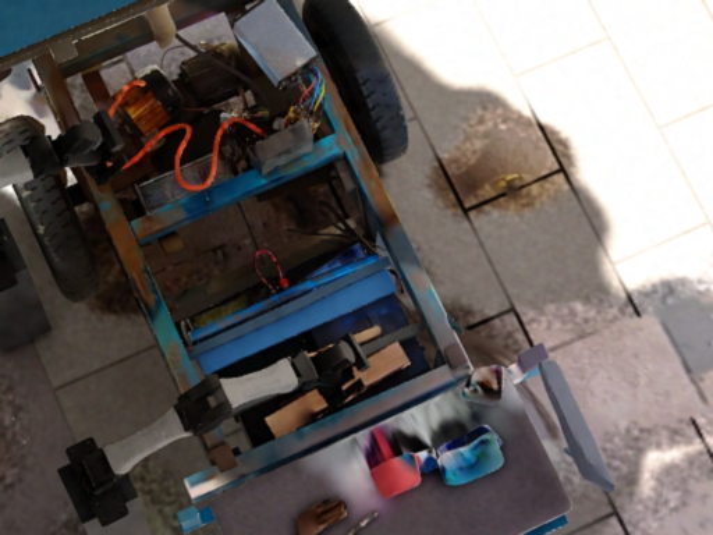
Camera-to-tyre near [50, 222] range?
4.41 m
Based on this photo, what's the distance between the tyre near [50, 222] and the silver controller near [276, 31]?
0.72 m
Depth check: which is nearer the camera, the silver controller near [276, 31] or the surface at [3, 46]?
the surface at [3, 46]
